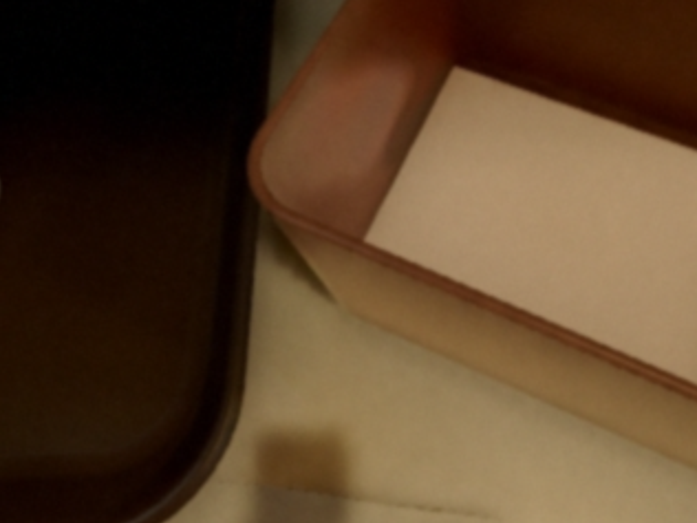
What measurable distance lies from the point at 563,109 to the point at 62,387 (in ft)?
0.651

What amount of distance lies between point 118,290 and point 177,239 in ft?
0.084

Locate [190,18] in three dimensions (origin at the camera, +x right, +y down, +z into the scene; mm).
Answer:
(-65, -107, 240)

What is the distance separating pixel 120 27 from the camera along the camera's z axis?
0.796 ft

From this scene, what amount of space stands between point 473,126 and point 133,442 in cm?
15.5

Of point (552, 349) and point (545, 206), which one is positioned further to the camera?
point (545, 206)

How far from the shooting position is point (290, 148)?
0.116 m

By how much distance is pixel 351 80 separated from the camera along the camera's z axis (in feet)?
0.424

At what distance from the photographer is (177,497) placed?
0.163 meters

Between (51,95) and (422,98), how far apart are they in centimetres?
15.3

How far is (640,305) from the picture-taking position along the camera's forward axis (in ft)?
0.544

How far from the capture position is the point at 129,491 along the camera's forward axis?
6.78 inches

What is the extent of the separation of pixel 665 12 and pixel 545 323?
0.432 feet

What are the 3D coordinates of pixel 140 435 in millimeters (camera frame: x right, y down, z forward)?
(-62, 53, 187)

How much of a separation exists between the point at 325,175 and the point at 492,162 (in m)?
0.079

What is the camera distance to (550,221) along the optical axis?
17.9 cm

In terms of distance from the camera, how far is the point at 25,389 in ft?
0.645

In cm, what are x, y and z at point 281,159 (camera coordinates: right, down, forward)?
(-1.2, -2.2, 11.5)

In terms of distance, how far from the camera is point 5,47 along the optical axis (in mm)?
246
